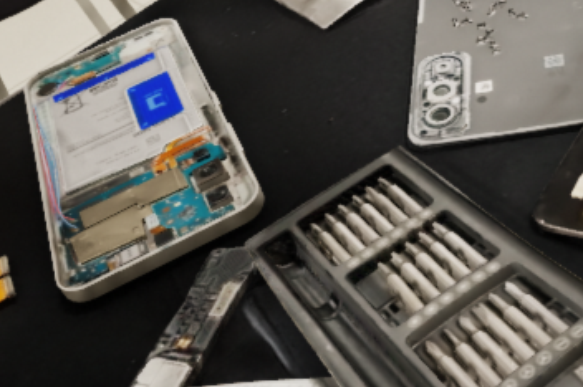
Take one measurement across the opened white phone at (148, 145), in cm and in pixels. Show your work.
Physical span ≈ 7.8 cm
Opposite edges: (41, 197), (221, 110)
Span in the image = √((221 - 41)² + (197 - 110)²) = 200 px
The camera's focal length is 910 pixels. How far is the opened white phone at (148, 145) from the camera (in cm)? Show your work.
Depth = focal length · physical span / span in the image = 910 · 7.8 / 200 = 35.5 cm
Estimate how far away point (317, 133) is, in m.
0.358
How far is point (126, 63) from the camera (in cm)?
42.2
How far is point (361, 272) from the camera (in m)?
0.266
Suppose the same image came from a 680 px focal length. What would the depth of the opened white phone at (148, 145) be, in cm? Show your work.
Depth = focal length · physical span / span in the image = 680 · 7.8 / 200 = 26.5 cm
